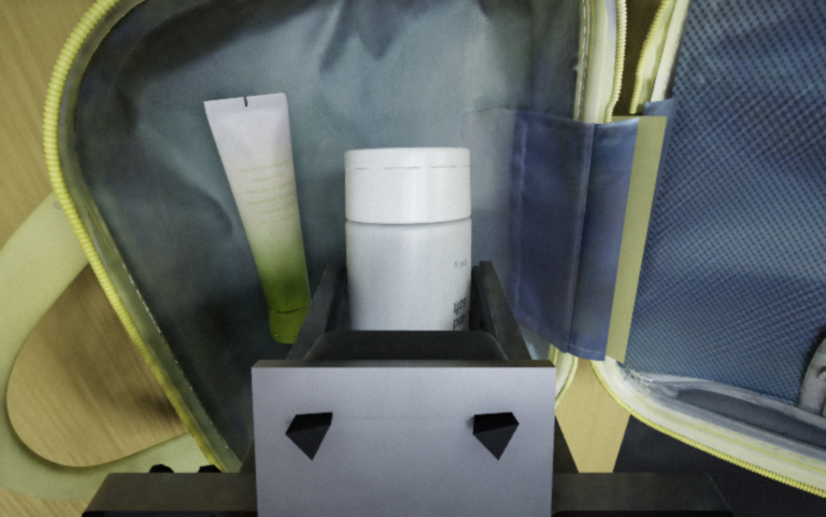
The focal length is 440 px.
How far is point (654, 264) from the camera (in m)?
0.279
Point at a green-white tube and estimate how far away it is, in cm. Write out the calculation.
Location: (256, 125)
Edges: (246, 106), (269, 306)
Size in the image = √((269 − 246)² + (306 − 106)²) = 201 px
Physical size ≈ 10.0 cm
Depth = focal length × physical size ÷ size in the image = 440 × 10.0 ÷ 201 = 21.9 cm
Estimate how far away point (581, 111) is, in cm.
21.9
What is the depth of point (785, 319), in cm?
26.2
